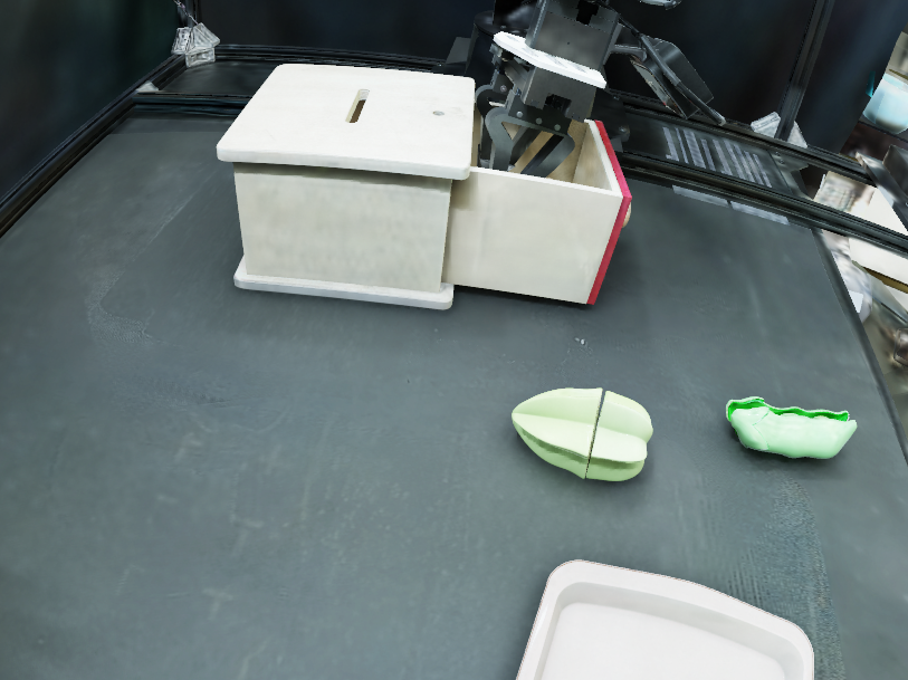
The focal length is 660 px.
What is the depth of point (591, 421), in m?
0.33
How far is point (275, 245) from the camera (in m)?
0.42
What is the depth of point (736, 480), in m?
0.35
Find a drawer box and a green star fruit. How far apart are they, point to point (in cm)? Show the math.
Drawer box: at (350, 137), depth ~ 36.7 cm
Green star fruit: at (614, 459), depth ~ 32.3 cm
Offset in the image plane ~ 23.2 cm
Depth offset = 36.7 - 32.3 = 4.4 cm
Distance = sqrt(offset in the image plane**2 + depth offset**2) = sqrt(23.2**2 + 4.4**2) = 23.6 cm
